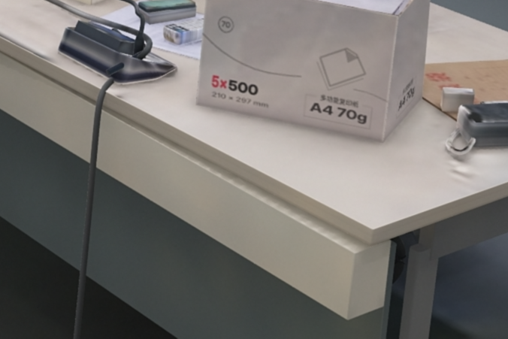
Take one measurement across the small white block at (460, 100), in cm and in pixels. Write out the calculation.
Real size ~ 5.5 cm
Edge pixels: (441, 99), (474, 101)
Apparent size = sqrt((474 - 441)**2 + (101 - 99)**2) = 33 px
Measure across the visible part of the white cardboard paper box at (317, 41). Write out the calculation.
Real size ~ 38.0 cm
Edge pixels: (203, 22), (425, 59)
Apparent size = sqrt((425 - 203)**2 + (59 - 22)**2) = 225 px
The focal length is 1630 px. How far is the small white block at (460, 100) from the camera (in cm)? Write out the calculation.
Distance from the camera = focal length * real size / apparent size = 1630 * 5.5 / 33 = 271.7 cm
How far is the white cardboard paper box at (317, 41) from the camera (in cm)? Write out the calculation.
Distance from the camera = focal length * real size / apparent size = 1630 * 38.0 / 225 = 275.3 cm
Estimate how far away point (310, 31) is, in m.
2.581
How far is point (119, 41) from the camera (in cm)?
275.5
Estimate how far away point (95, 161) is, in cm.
273.0
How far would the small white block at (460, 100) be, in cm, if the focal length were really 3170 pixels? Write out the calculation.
Distance from the camera = focal length * real size / apparent size = 3170 * 5.5 / 33 = 528.3 cm
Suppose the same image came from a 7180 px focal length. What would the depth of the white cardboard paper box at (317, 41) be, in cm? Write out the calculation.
Distance from the camera = focal length * real size / apparent size = 7180 * 38.0 / 225 = 1212.6 cm
